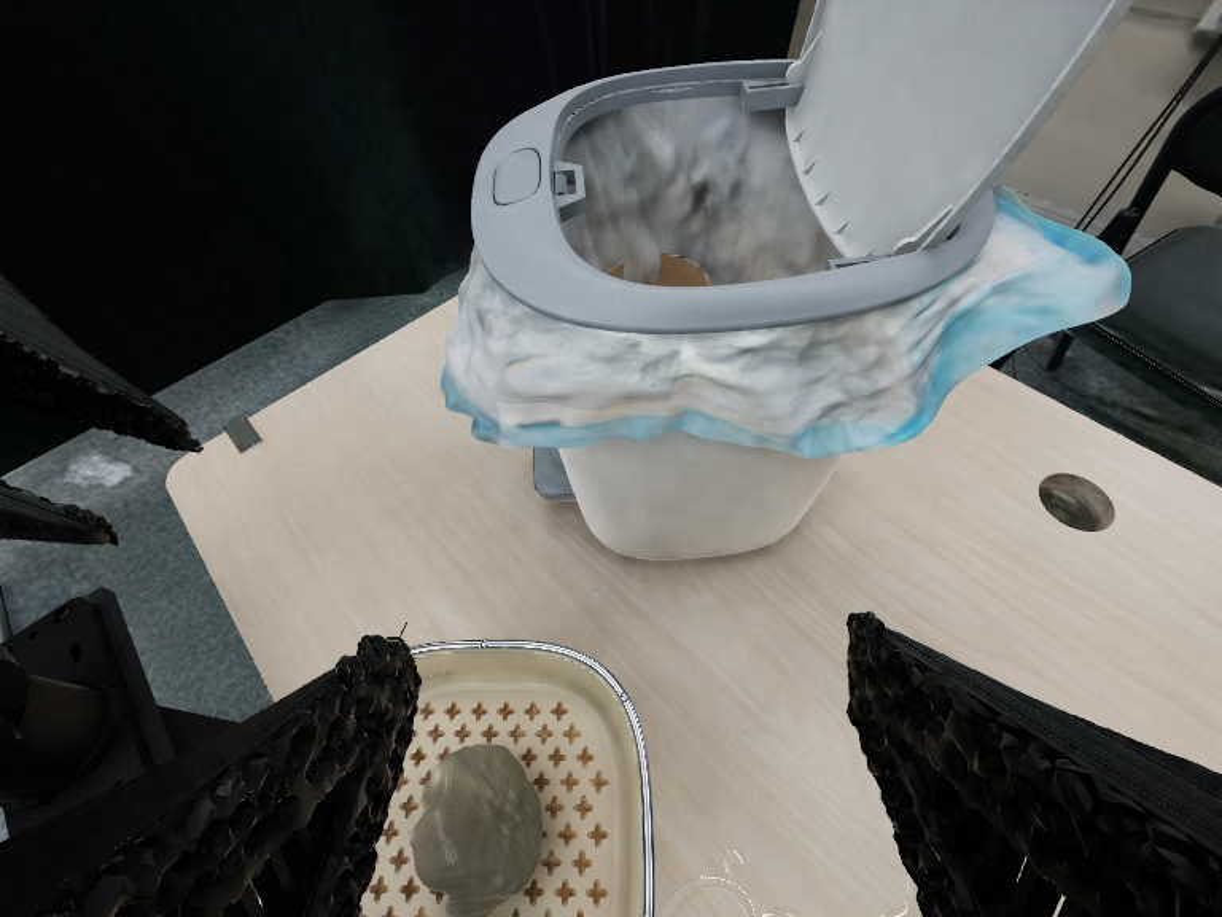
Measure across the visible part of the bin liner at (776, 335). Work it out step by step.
Real size ≈ 25.7 cm
Opposite edges: (442, 374), (1129, 294)
Size in the image = sqrt((1129 - 442)^2 + (374 - 294)^2) = 692 px
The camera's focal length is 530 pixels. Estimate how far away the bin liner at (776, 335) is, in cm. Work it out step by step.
Depth = focal length * real size / size in the image = 530 * 25.7 / 692 = 19.7 cm
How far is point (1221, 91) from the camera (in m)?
0.592
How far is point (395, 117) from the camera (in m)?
1.264
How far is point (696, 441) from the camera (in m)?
0.255
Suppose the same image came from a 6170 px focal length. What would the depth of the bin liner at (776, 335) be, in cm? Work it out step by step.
Depth = focal length * real size / size in the image = 6170 * 25.7 / 692 = 229.1 cm
